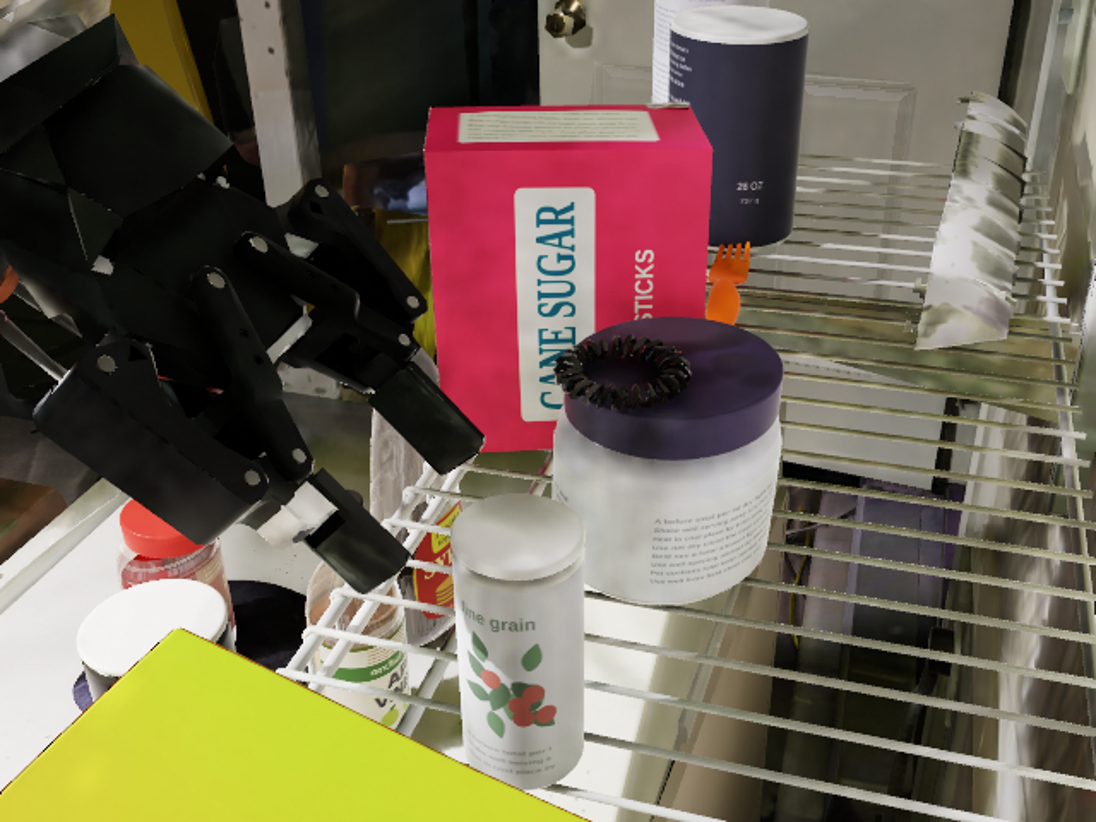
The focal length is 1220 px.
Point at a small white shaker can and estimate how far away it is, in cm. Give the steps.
Pixel: (492, 550)
Opposite edges: (457, 642), (583, 642)
Size in the image = 583 − 457 = 126 px
True size ≈ 4.0 cm
Distance = focal length × true size / size in the image = 1220 × 4.0 / 126 = 38.7 cm
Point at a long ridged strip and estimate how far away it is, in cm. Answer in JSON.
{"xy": [959, 257], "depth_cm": 69.5}
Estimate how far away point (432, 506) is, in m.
0.58
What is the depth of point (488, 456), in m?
1.15
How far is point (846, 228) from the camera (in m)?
2.14
